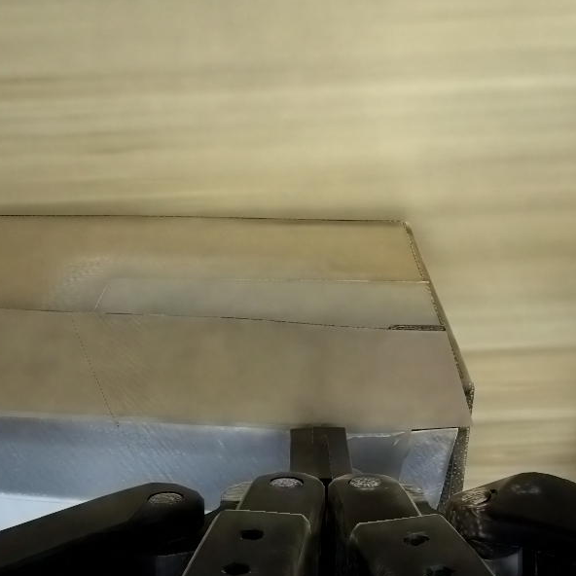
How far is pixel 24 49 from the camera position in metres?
0.246

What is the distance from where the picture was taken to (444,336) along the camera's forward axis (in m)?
0.157

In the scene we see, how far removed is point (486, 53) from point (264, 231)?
0.096 meters

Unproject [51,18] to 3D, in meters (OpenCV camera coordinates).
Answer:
(-0.078, -0.089, 0.242)

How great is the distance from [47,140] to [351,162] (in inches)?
4.23

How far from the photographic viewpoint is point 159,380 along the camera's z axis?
166mm

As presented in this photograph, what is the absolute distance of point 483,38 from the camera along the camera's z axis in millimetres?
243

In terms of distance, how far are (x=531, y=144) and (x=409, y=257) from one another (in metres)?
0.065

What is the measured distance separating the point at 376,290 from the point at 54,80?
13.2 centimetres

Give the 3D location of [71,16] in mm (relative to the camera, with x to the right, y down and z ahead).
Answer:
(-71, -89, 241)

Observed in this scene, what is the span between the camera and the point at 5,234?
253mm

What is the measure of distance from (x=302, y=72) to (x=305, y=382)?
0.127m

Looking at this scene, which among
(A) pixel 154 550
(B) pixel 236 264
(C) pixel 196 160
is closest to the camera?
(A) pixel 154 550

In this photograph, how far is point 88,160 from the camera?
0.861 ft

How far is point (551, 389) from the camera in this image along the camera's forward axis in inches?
11.88

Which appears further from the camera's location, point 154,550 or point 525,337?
point 525,337

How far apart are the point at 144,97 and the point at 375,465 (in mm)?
151

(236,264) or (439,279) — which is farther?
(439,279)

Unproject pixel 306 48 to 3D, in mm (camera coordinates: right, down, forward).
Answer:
(6, -80, 245)

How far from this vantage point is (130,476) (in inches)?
7.02

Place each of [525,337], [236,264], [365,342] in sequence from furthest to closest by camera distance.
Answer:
[525,337] → [236,264] → [365,342]

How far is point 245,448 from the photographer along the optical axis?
0.561ft

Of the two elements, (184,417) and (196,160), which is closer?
(184,417)
